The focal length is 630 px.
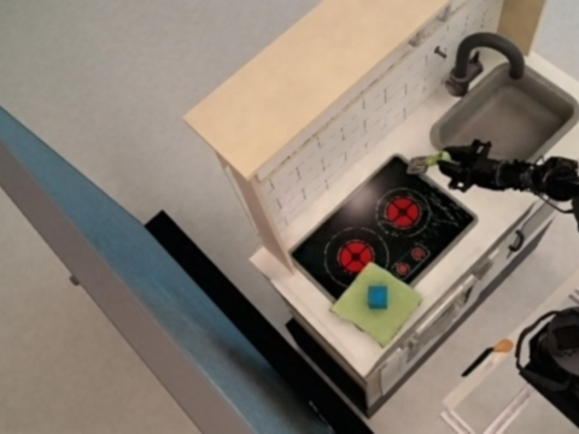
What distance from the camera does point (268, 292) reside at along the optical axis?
70.26 inches

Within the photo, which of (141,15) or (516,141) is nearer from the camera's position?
(516,141)

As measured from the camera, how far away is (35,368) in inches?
70.70

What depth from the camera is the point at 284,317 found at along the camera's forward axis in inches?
68.85

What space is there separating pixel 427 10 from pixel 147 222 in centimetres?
136.1

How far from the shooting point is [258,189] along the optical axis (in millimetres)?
776

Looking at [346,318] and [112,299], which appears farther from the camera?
[346,318]

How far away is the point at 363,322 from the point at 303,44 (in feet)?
1.562

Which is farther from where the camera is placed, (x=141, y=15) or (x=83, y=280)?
(x=141, y=15)

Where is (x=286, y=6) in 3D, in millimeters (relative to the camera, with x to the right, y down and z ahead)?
(-10, -728, 2187)

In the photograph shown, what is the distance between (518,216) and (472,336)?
26.85 inches

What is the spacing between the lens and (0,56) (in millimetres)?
2280

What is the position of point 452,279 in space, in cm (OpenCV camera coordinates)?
(26.9, 10.2, 103.1)

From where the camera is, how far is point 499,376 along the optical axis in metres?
1.604

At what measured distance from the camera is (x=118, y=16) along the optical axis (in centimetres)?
227.7

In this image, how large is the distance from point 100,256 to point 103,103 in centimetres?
141.0

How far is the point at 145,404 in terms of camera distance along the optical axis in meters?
1.710
